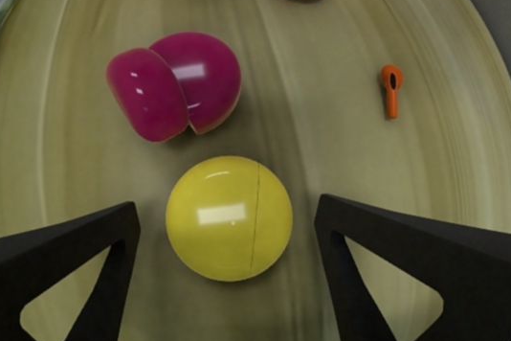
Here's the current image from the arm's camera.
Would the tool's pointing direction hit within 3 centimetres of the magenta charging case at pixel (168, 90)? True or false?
false

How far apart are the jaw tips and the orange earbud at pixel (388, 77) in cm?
It measures 11.2 centimetres.

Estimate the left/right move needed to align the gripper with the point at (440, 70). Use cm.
Estimate: 16.6 centimetres to the right.

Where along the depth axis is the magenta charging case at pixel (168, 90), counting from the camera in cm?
Roughly 7.4 centimetres.

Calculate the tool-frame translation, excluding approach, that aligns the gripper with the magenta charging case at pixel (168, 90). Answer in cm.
The alignment correction needed for the magenta charging case at pixel (168, 90) in the gripper frame is 2.0 centimetres to the left and 4.3 centimetres up.

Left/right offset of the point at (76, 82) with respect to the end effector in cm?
For the point at (76, 82): 9.0 centimetres to the left.

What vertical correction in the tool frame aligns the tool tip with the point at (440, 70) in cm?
Shift 7.0 centimetres up to line up.

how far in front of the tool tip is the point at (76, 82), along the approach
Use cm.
5.4 centimetres or so.

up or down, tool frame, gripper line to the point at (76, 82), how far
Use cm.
Looks like 4.9 centimetres up.

